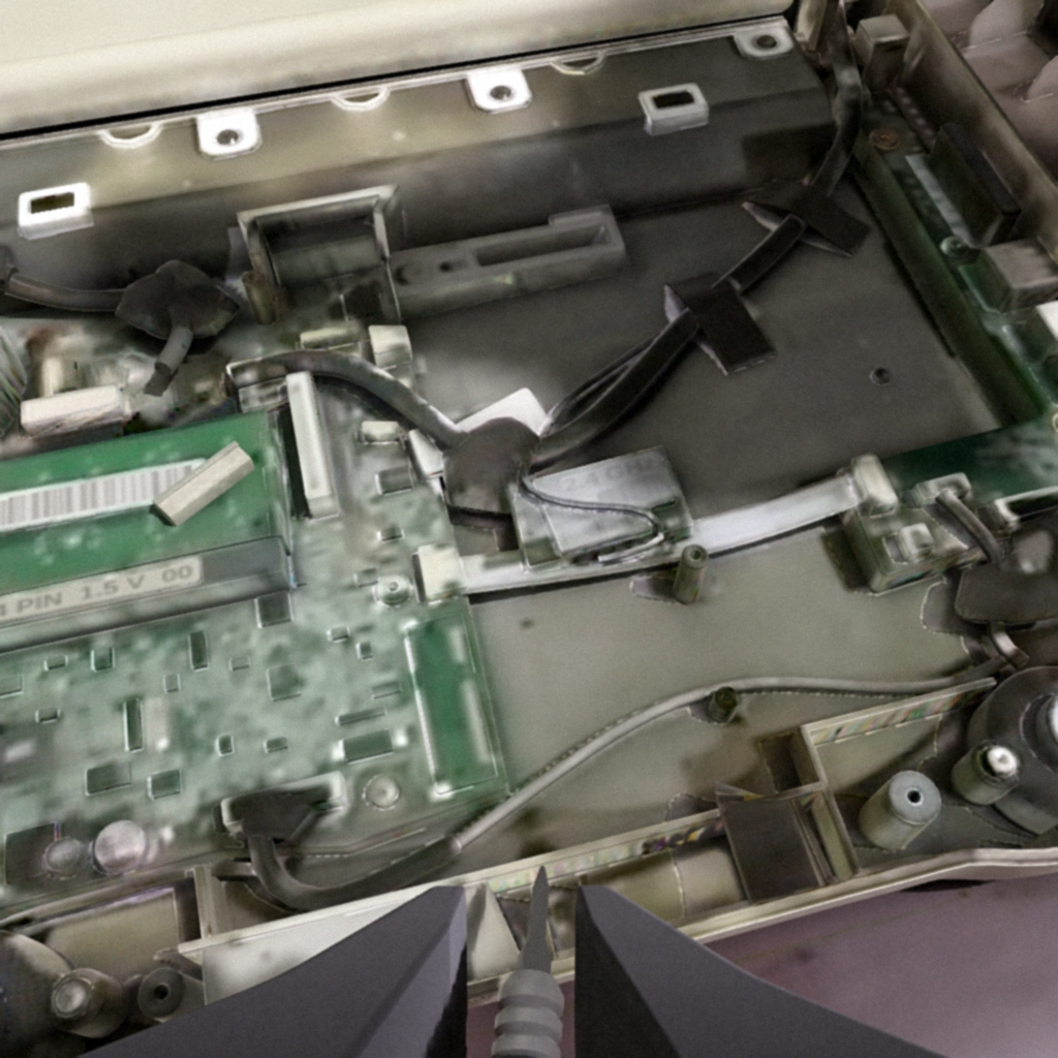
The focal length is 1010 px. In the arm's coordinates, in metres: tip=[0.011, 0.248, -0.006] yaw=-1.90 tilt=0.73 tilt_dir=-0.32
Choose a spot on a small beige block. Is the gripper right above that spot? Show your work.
Small beige block: at (185, 494)
Where the gripper would land: (525, 1007)
Offset right in the picture: about -0.059 m
Offset up in the picture: about 0.082 m
Picture right, in the arm's axes = (cos(yaw), sin(yaw)) = (cos(-1.90), sin(-1.90)) = (-0.323, -0.946)
Picture up, in the arm's axes = (-sin(yaw), cos(yaw)) = (0.946, -0.323)
Move = offset right * picture right + offset up * picture up = -0.059 * (-0.323, -0.946) + 0.082 * (0.946, -0.323) = (0.097, 0.029) m
New position = tip + move = (0.011, 0.248) + (0.097, 0.029) = (0.108, 0.277) m
Length of the move = sqrt(0.097^2 + 0.029^2) = 0.101 m
Lined up (within 0.02 m)? 0.101 >= 0.02, so no
